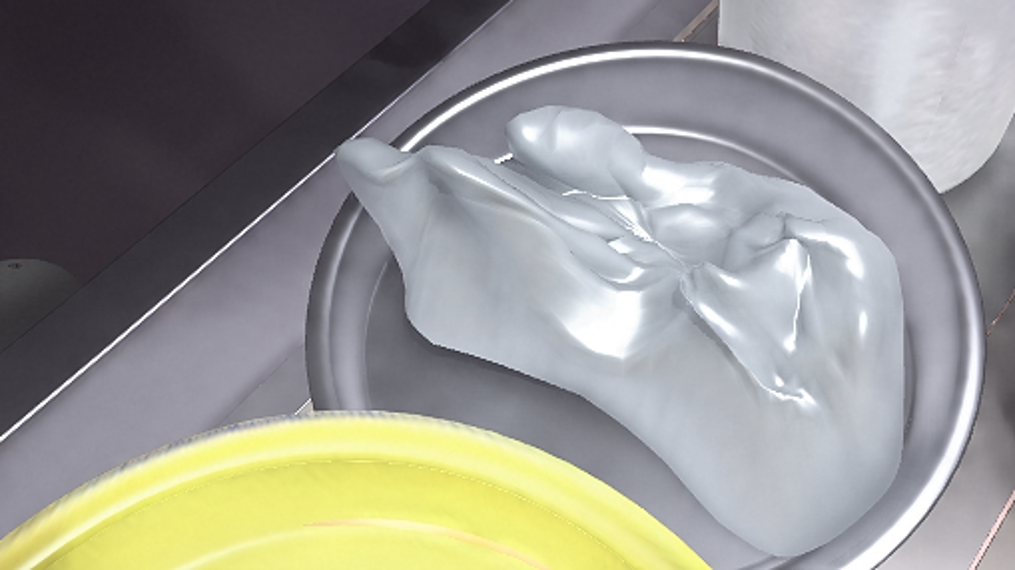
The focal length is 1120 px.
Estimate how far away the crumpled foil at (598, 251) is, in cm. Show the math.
Physical size ≈ 16.7 cm
Endpoints: (430, 145), (903, 444)
Apparent size = sqrt((903 - 430)^2 + (444 - 145)^2) = 560 px
Distance from the camera = focal length * physical size / apparent size = 1120 * 16.7 / 560 = 33.4 cm
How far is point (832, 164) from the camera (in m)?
0.414
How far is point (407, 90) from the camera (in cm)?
47.2
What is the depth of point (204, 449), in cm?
30.1
